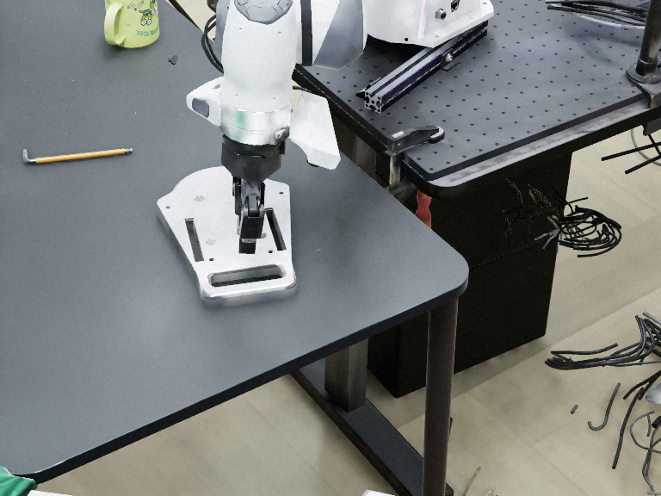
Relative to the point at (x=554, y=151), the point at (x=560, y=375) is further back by 0.73 meters.
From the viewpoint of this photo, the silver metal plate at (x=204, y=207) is 2.04 meters away.
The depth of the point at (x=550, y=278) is 2.88 meters.
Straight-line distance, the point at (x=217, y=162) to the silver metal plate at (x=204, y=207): 0.14 meters.
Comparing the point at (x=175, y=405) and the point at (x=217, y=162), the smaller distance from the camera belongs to the point at (x=175, y=405).
